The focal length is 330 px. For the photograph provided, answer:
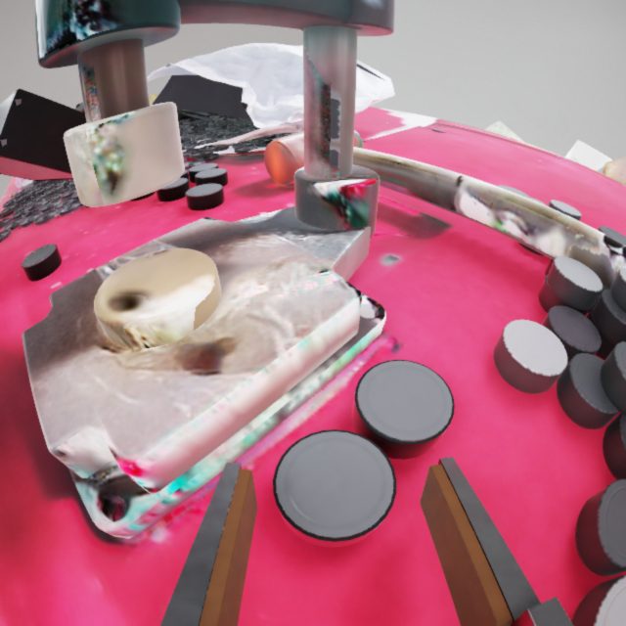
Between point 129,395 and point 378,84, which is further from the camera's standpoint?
point 378,84

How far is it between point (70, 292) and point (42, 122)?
0.418 feet

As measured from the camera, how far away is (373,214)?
6.38 inches

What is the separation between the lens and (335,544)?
0.236 feet

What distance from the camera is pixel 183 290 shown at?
104 millimetres

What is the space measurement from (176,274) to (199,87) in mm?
707

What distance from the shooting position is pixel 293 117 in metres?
0.359

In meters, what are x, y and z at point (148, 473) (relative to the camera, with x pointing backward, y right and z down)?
(-0.072, -0.044, 0.043)

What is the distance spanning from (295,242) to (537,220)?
15.3cm

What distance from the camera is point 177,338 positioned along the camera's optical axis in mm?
100

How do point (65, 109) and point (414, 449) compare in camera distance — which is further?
point (65, 109)

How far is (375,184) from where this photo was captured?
15.1 centimetres

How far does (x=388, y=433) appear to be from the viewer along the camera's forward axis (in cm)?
9.3

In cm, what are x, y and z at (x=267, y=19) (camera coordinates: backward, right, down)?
(-8.8, -1.8, -11.4)

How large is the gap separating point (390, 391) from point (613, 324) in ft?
0.418

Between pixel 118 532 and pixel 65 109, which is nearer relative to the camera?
pixel 118 532

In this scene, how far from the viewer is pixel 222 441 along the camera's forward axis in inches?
3.64
